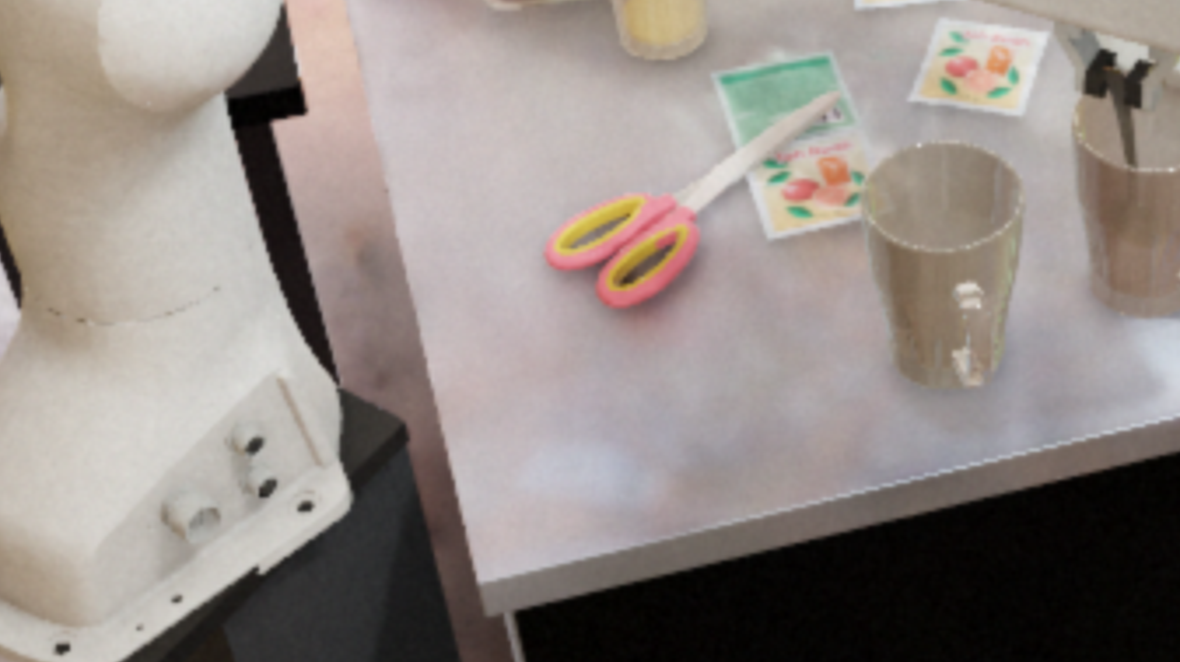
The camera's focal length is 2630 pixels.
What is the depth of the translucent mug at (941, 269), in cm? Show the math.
Real span ≈ 12.7 cm
Edge pixels: (941, 140), (941, 388)
Apparent span = 388 - 140 = 248 px
Depth = focal length × real span / apparent span = 2630 × 12.7 / 248 = 134.7 cm
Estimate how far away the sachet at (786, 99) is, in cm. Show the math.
Real span ≈ 7.2 cm
Edge pixels: (724, 111), (847, 88)
Apparent span = √((847 - 724)² + (111 - 88)²) = 125 px
Depth = focal length × real span / apparent span = 2630 × 7.2 / 125 = 151.5 cm
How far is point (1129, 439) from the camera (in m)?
1.33
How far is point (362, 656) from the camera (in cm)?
141.2
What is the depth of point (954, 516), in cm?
136.3
